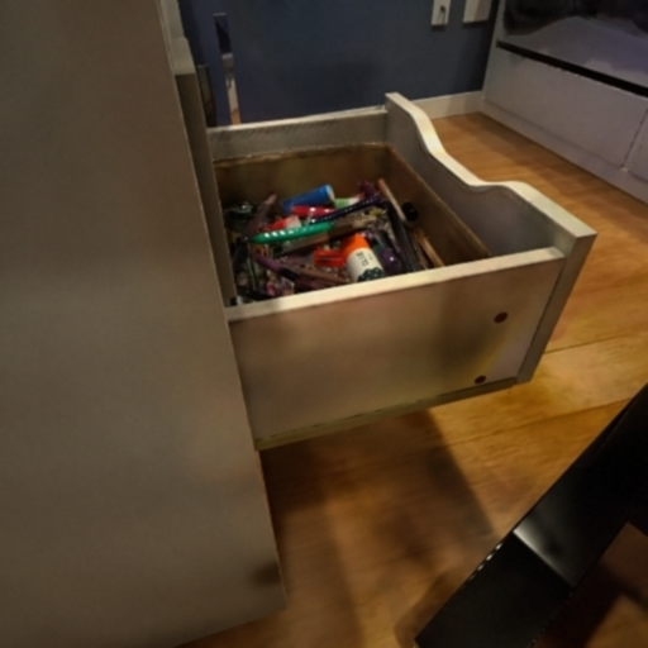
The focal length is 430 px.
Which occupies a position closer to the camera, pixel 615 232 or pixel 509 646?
pixel 509 646

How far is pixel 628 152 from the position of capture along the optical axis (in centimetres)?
128.3

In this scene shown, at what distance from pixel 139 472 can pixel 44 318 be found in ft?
0.417

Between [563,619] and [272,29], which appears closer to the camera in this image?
[563,619]

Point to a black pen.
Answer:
(401,236)

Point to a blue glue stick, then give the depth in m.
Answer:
(315, 198), 0.423 m

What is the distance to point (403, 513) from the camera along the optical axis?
61.5 cm

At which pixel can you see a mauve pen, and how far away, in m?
(277, 267), 0.349 m

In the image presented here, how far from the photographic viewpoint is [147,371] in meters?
0.213

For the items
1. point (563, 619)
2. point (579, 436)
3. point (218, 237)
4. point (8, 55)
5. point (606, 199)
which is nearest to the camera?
point (8, 55)

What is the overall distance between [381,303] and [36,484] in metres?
0.224

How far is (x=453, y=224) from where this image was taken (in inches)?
13.47

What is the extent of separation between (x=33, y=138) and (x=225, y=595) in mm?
448

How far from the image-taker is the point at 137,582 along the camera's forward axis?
36.3 cm

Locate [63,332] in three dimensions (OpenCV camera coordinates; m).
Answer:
(-0.112, 0.004, 0.186)

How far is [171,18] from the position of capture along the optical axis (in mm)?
320

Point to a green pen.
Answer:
(298, 234)

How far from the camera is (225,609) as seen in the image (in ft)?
1.517

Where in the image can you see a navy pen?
[358, 206]

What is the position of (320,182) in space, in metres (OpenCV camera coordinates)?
(-0.003, -0.152, 0.464)

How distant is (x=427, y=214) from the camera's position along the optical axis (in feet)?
1.269

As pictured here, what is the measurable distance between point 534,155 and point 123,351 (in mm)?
1728
